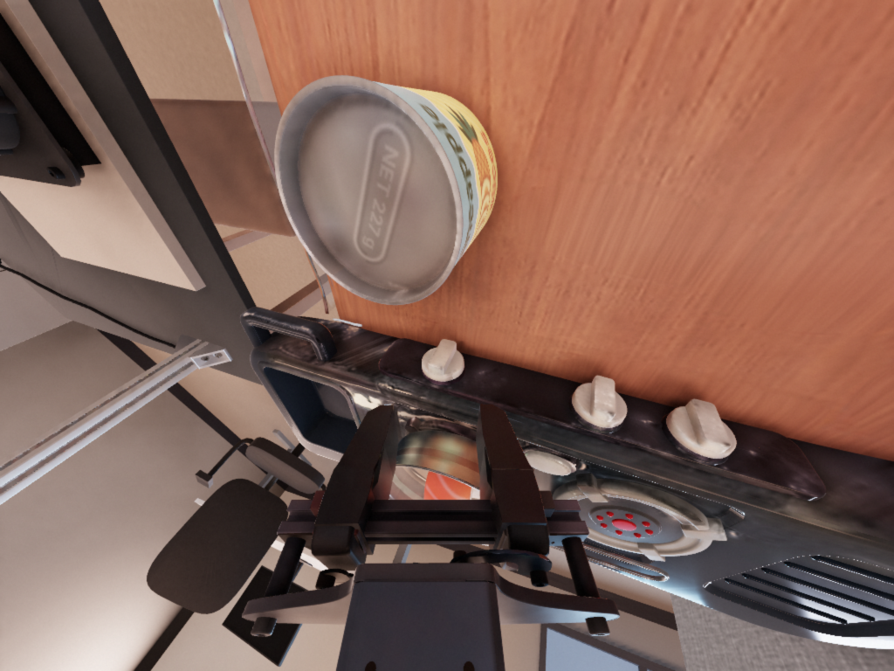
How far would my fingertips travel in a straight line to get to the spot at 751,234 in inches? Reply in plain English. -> Straight-line range from the fingertips to the spot at 751,234: 5.7 inches.
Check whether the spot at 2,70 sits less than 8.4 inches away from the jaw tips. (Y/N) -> N
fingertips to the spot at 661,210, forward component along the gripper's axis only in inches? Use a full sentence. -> Counting only the direction the gripper points, the spot at 661,210 is ahead of the jaw tips by 1.4 inches.
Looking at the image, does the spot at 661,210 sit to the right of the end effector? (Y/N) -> Y
